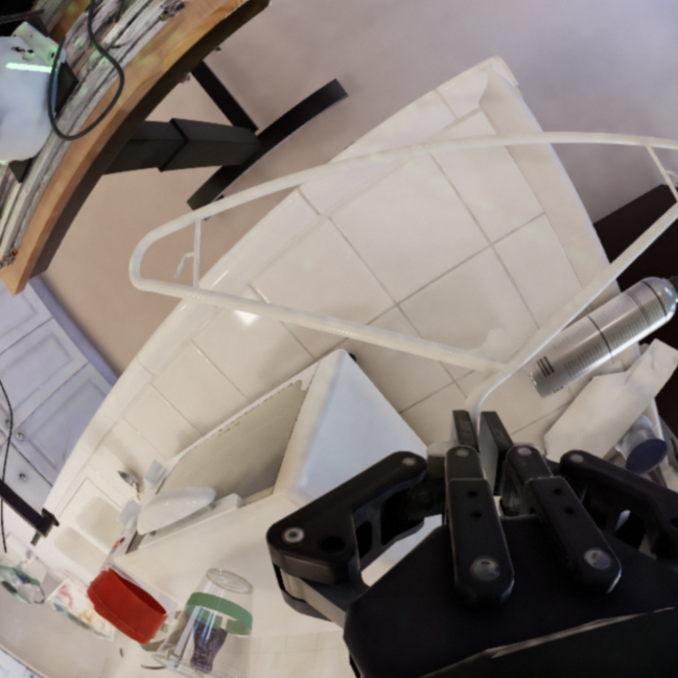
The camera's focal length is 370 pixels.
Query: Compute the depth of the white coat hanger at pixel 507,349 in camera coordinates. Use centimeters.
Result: 15.8
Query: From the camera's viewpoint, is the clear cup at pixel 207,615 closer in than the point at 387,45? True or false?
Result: True.
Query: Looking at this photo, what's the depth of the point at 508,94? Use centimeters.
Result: 26.1
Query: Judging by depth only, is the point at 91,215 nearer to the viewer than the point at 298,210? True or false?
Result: False.
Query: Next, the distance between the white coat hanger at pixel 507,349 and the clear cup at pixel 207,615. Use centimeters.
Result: 30.8
